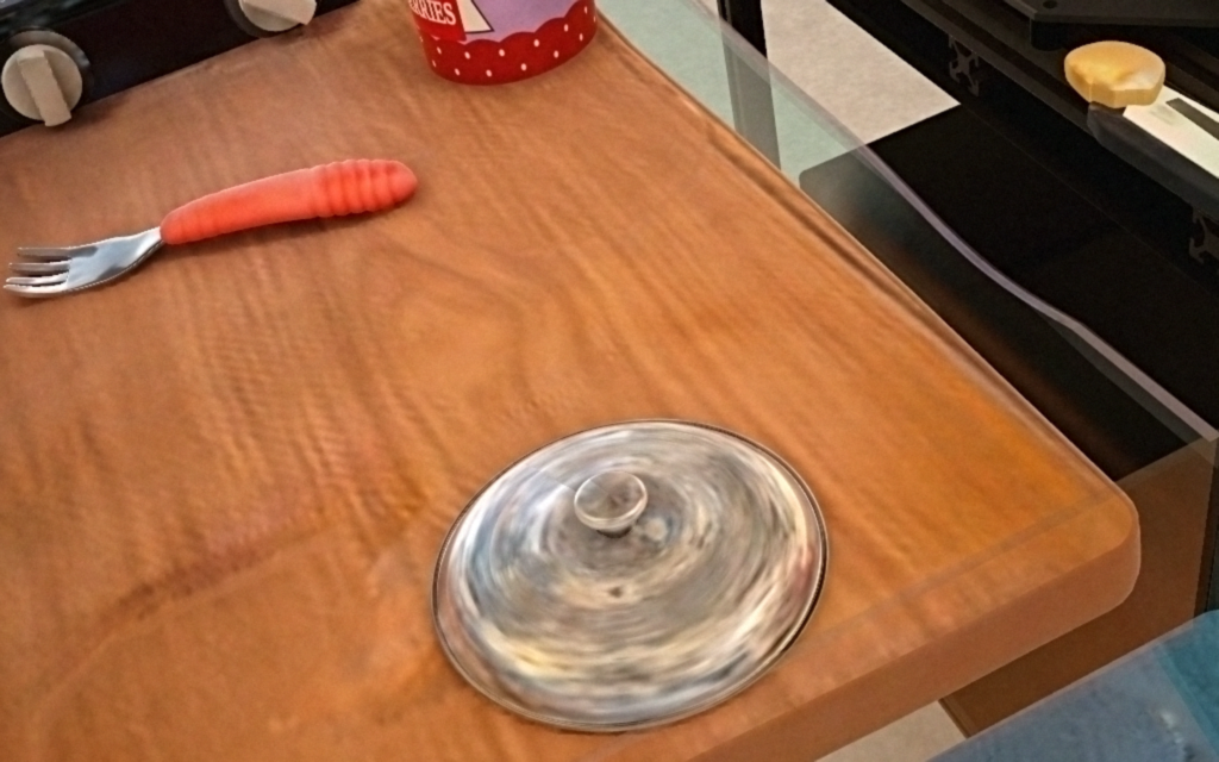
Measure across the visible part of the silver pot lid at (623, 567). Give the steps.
Real size ≈ 9.2 cm
Opposite edges: (447, 658), (801, 477)
Size in pixels = √((801 - 447)² + (658 - 477)²) = 398 px
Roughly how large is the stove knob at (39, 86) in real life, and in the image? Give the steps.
Real size ≈ 2.8 cm
Opposite edges: (26, 116), (57, 48)
Size in pixels = √((57 - 26)² + (116 - 48)²) = 75 px
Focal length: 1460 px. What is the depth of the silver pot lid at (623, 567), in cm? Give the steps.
Depth = focal length × real size / size in pixels = 1460 × 9.2 / 398 = 33.7 cm
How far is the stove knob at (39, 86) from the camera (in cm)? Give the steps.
Depth = focal length × real size / size in pixels = 1460 × 2.8 / 75 = 54.5 cm
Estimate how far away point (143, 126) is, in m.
0.54
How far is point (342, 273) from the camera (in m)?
0.45
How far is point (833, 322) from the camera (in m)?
0.39
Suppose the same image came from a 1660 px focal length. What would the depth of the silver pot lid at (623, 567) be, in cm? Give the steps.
Depth = focal length × real size / size in pixels = 1660 × 9.2 / 398 = 38.4 cm
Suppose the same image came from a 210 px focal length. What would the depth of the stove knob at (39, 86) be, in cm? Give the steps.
Depth = focal length × real size / size in pixels = 210 × 2.8 / 75 = 7.8 cm
